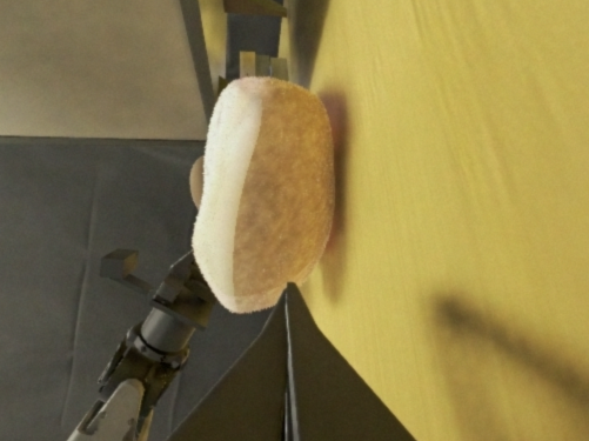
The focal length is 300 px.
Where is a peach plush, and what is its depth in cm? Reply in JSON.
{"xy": [266, 241], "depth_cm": 20.7}
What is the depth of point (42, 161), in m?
1.161
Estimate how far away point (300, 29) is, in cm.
43.4
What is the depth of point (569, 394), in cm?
6.8
